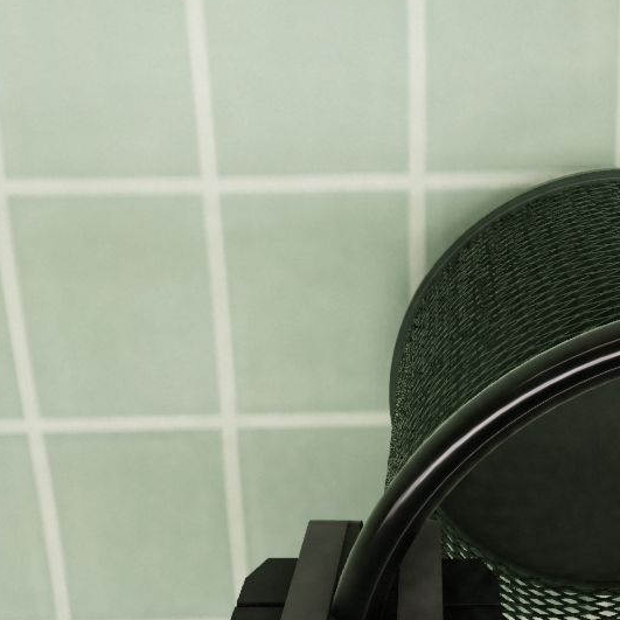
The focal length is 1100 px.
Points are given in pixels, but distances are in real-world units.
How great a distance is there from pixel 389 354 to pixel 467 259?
0.038 metres

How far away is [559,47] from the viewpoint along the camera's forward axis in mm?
198

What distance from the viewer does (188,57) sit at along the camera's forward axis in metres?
0.205

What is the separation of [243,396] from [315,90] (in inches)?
2.43

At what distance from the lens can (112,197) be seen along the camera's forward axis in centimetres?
21.4

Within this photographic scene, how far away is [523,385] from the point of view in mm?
107

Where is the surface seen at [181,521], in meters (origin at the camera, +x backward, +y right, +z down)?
(-0.233, -0.027, 0.045)

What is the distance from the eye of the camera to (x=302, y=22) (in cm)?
20.1

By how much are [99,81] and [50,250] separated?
0.110 ft

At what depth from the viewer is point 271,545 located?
23.2 cm

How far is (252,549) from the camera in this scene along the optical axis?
0.233 metres

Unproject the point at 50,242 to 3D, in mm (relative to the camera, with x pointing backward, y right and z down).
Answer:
(-218, -48, -12)

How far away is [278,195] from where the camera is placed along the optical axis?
0.691ft

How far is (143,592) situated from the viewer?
238 millimetres

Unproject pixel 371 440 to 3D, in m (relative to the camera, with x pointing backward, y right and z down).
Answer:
(-0.223, 0.013, 0.027)
